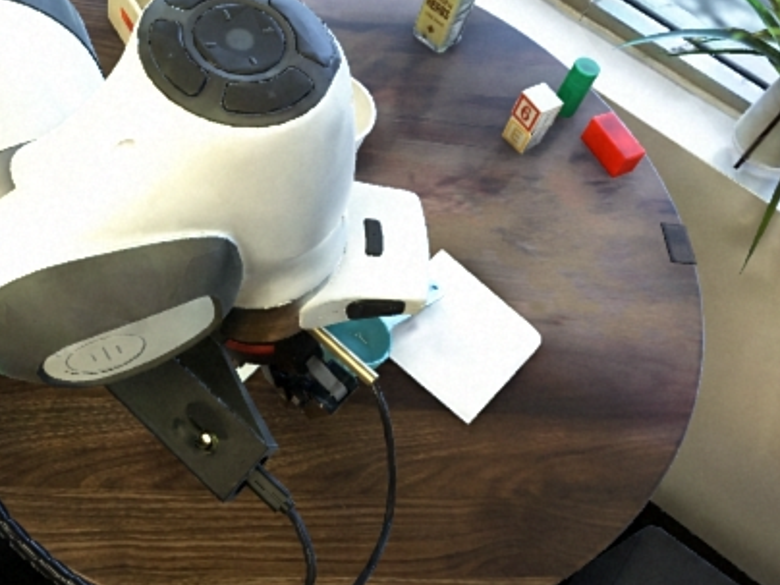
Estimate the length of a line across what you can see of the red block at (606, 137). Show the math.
True size ≈ 6.7 cm
Edges: (592, 120), (633, 170)
Apparent size = √((633 - 592)² + (170 - 120)²) = 65 px
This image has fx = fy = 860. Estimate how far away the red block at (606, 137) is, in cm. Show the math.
Distance from the camera = focal length × true size / apparent size = 860 × 6.7 / 65 = 88.6 cm
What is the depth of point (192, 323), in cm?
34.2
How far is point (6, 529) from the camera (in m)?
0.471
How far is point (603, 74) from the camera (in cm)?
129.5
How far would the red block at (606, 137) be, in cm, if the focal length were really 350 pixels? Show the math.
Distance from the camera = focal length × true size / apparent size = 350 × 6.7 / 65 = 36.1 cm
